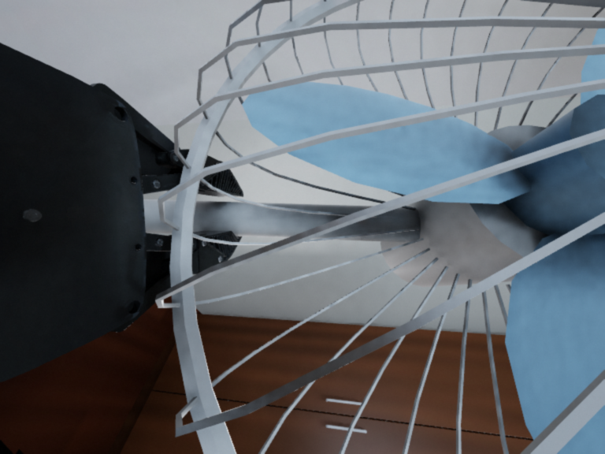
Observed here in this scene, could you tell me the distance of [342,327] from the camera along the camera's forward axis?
112.5 centimetres

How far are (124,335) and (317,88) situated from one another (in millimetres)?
1310

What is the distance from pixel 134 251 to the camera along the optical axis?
0.233 ft

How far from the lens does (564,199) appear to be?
87mm

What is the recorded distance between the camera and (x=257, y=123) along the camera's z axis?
104 millimetres

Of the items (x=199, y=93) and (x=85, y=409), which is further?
(x=85, y=409)

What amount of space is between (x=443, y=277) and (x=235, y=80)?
0.22 meters

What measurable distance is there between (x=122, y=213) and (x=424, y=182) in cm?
11.8

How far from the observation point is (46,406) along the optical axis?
0.67m

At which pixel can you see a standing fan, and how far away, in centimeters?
[469, 227], 11.5 centimeters

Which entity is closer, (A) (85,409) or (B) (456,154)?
(B) (456,154)

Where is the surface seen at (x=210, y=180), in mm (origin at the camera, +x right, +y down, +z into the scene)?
(-66, -33, 140)

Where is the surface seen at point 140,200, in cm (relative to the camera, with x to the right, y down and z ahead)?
(-6.1, -1.0, 7.3)

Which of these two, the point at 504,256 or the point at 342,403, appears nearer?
the point at 504,256

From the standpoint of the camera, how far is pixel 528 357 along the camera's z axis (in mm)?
91

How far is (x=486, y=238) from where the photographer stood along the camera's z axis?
0.358 ft

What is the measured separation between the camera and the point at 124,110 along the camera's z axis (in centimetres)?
6.7

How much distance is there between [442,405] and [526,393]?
1167mm
